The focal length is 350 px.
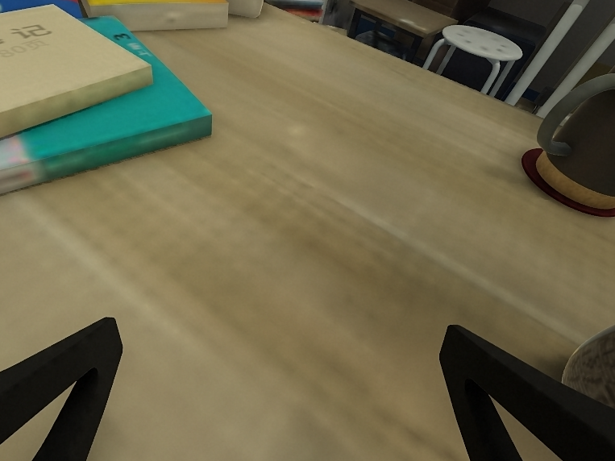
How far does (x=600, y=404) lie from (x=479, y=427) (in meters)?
0.031

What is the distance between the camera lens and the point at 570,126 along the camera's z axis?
12.61 inches

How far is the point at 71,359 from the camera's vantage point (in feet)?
0.259

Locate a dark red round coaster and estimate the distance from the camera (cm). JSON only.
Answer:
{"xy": [530, 164], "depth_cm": 35.6}

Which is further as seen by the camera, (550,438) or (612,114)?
(612,114)

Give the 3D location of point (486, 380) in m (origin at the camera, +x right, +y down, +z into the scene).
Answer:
(0.042, 0.036, 0.090)

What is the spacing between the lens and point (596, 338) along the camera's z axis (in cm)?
18.7

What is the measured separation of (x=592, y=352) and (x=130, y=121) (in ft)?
0.988

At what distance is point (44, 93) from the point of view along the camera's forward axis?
21.4 centimetres

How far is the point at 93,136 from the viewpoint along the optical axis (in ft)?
0.733

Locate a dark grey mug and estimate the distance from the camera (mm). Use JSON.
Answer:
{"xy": [592, 160], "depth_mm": 306}

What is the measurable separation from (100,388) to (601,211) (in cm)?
38.7

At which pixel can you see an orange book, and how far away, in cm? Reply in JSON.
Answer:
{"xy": [182, 2], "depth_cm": 38.4}

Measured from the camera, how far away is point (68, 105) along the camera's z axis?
227mm

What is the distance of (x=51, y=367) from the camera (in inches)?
2.84

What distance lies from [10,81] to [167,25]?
22.5 cm

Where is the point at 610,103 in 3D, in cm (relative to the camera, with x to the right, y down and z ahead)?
(21.8, -9.3, 28.9)

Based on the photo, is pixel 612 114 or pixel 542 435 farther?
pixel 612 114

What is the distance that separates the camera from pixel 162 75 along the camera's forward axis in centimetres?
28.8

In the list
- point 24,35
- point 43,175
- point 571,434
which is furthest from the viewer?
point 24,35
